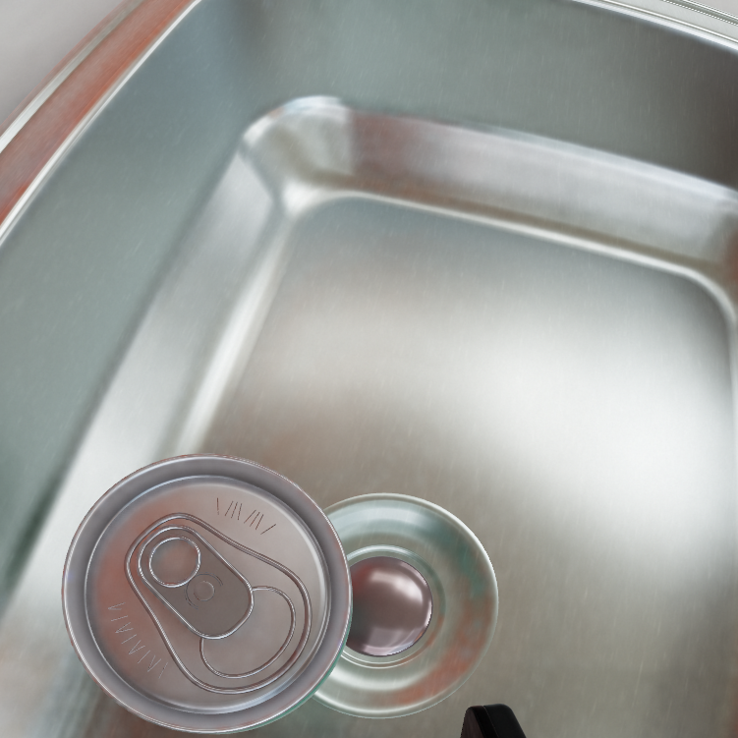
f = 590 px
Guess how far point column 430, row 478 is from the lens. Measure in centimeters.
About 21.9 cm.

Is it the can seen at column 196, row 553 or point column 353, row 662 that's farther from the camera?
Point column 353, row 662 is deeper.

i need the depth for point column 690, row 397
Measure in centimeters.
Its depth is about 23.3 cm.

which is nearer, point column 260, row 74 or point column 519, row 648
It looks like point column 519, row 648 is nearer.

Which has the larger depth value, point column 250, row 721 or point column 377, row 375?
Point column 377, row 375 is the farther one.

